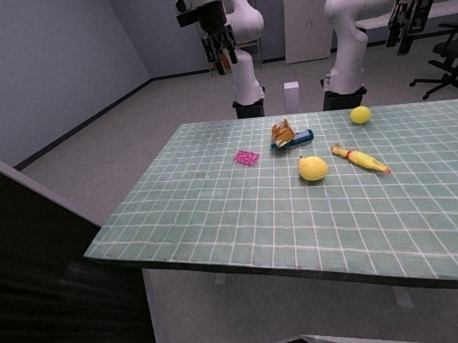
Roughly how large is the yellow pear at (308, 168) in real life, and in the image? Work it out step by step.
Actual size ≈ 7.5 cm
Opposite edges: (299, 168), (327, 168)
Apparent size = 327 - 299 = 28 px
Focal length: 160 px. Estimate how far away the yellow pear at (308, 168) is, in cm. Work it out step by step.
Depth = focal length · actual size / apparent size = 160 · 7.5 / 28 = 42.9 cm
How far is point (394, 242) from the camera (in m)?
0.340
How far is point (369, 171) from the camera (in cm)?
47.4
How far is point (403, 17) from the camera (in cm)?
35.6
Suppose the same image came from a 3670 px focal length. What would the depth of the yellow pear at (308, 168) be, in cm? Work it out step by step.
Depth = focal length · actual size / apparent size = 3670 · 7.5 / 28 = 983.0 cm
